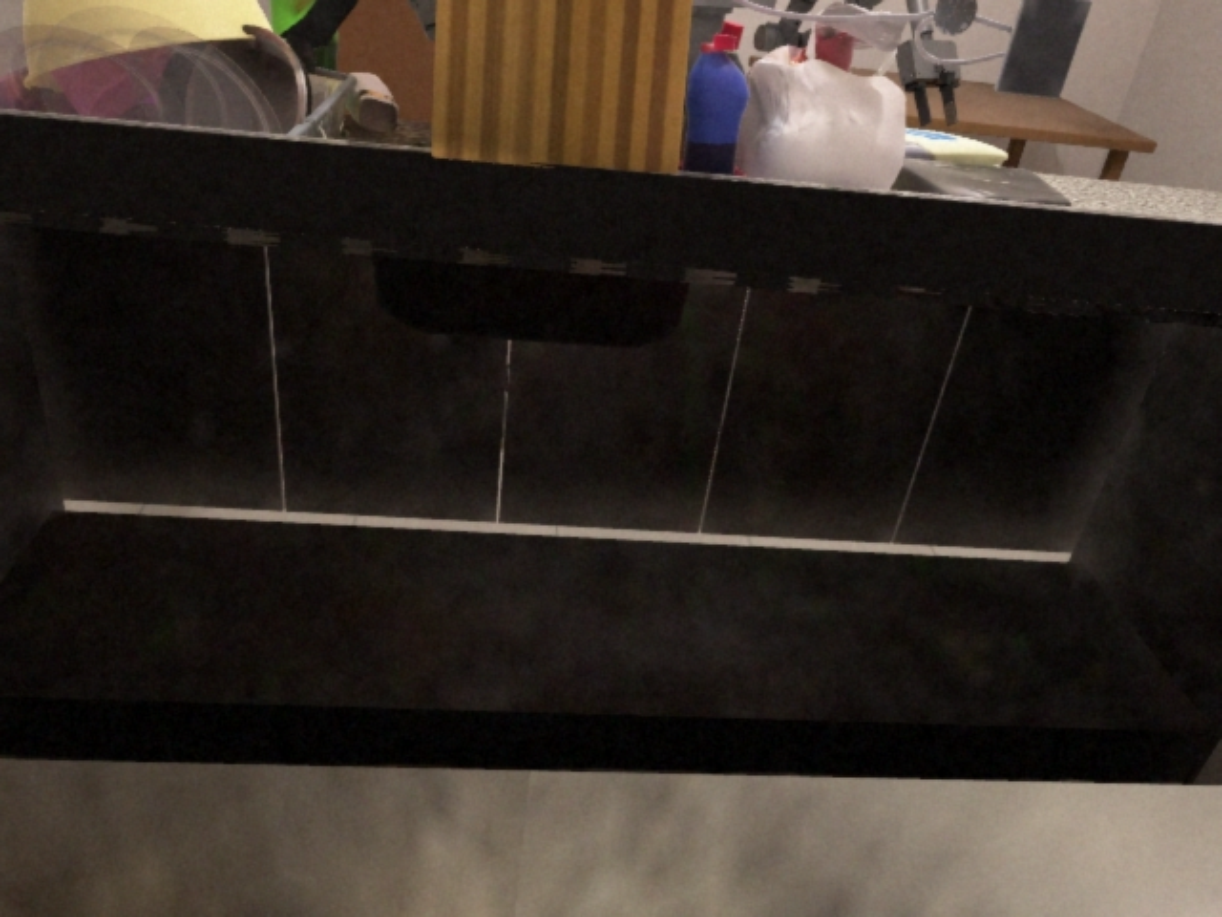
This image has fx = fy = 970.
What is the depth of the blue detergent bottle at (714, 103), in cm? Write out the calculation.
Actual span ≈ 7.1 cm
Edge pixels: (685, 101), (746, 106)
Apparent span = √((746 - 685)² + (106 - 101)²) = 61 px
Depth = focal length · actual span / apparent span = 970 · 7.1 / 61 = 112.9 cm
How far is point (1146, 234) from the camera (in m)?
1.190
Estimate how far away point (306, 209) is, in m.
1.100
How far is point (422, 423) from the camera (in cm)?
186.6
